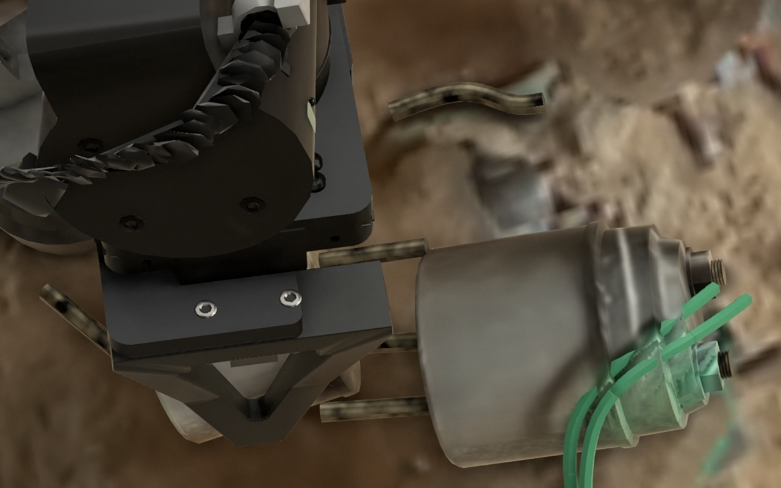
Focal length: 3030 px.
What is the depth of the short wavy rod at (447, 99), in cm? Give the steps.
Actual size ≈ 4.6 cm
Opposite edges: (387, 103), (543, 95)
Size in pixels = √((543 - 387)² + (103 - 95)²) = 156 px
Distance from the camera = focal length · actual size / size in pixels = 3030 · 4.6 / 156 = 89.3 cm
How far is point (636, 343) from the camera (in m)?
0.788
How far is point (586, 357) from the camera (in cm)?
78.8
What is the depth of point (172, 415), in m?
0.825
